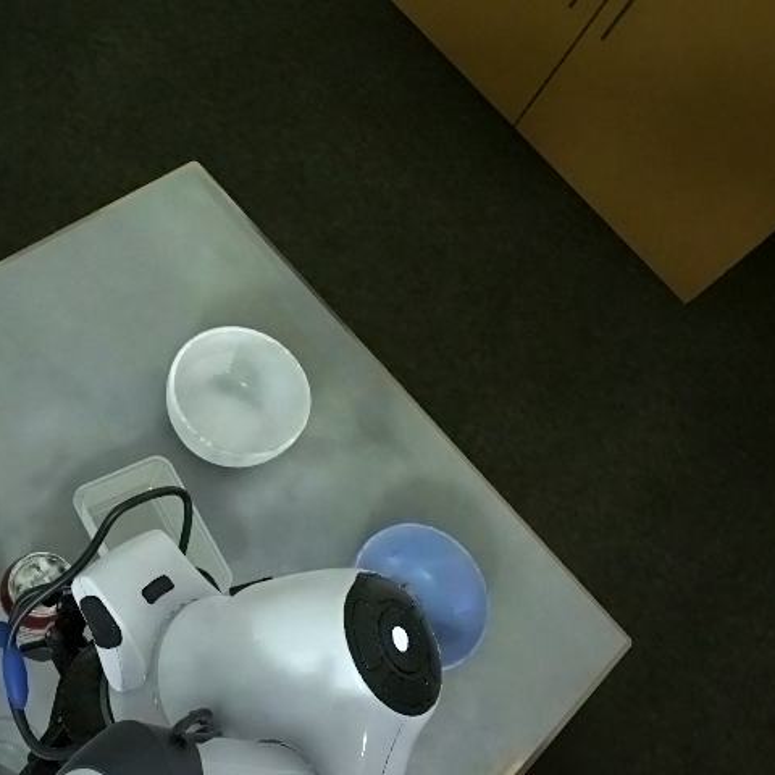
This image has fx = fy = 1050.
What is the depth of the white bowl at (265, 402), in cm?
109.4
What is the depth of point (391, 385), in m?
1.217
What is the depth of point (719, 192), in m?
2.270
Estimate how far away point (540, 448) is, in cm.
220.0
